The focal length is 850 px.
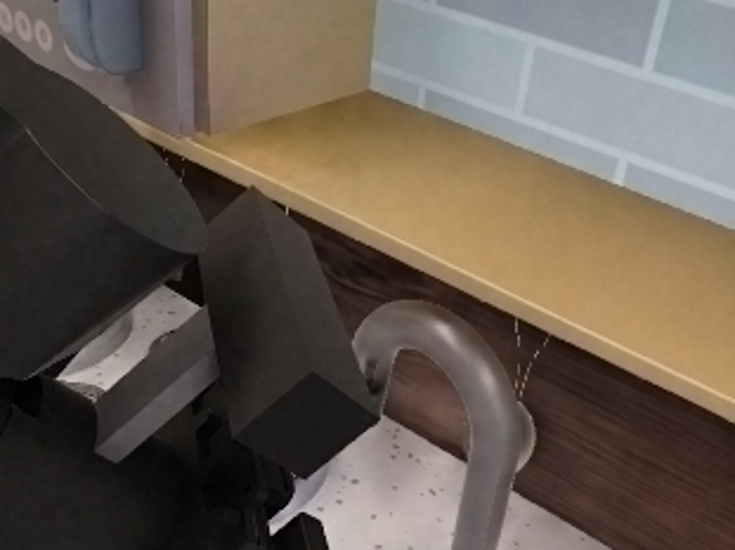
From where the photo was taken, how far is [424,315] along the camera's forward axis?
0.352 m

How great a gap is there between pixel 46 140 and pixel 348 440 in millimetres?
95

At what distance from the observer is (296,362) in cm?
19.8

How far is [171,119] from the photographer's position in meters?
0.375

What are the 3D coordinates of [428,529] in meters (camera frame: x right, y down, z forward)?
(0.037, 0.155, 0.511)

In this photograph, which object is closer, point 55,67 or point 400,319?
point 400,319

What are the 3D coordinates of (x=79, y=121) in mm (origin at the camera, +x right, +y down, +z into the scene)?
(-65, -35, 200)

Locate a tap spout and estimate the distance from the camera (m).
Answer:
[485, 463], 0.344 m

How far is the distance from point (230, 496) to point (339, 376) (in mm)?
66

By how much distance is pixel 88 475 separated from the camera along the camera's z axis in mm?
232

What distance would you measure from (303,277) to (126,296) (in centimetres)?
5.7

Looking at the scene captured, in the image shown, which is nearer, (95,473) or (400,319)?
(95,473)

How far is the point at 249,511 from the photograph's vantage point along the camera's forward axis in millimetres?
241

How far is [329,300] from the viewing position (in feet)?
0.799

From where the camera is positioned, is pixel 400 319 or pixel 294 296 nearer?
pixel 294 296

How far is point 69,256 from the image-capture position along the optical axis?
18.1 centimetres

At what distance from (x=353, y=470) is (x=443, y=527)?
0.235 ft

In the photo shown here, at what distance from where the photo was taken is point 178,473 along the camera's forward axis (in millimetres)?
257
